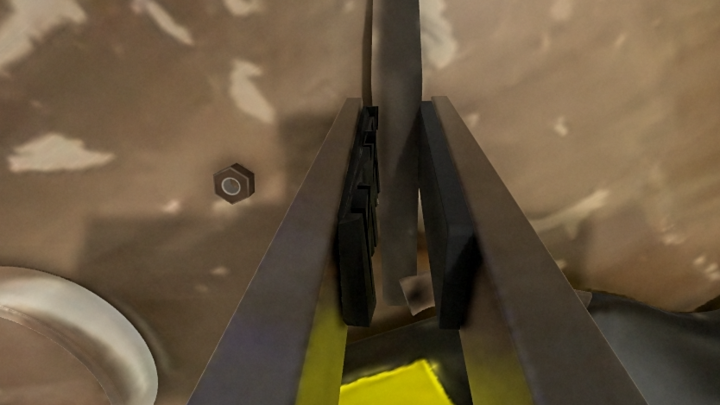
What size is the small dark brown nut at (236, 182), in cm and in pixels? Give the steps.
Physical span ≈ 1.4 cm
Edges: (214, 194), (254, 173)
Span in the image = sqrt((254 - 214)^2 + (194 - 173)^2) = 45 px
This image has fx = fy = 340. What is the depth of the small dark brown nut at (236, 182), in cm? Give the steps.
Distance from the camera = focal length * physical span / span in the image = 340 * 1.4 / 45 = 10.6 cm
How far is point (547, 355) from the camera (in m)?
0.025
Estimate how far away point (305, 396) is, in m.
0.026
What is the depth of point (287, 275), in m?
0.033
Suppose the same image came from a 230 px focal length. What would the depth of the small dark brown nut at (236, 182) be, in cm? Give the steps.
Distance from the camera = focal length * physical span / span in the image = 230 * 1.4 / 45 = 7.2 cm
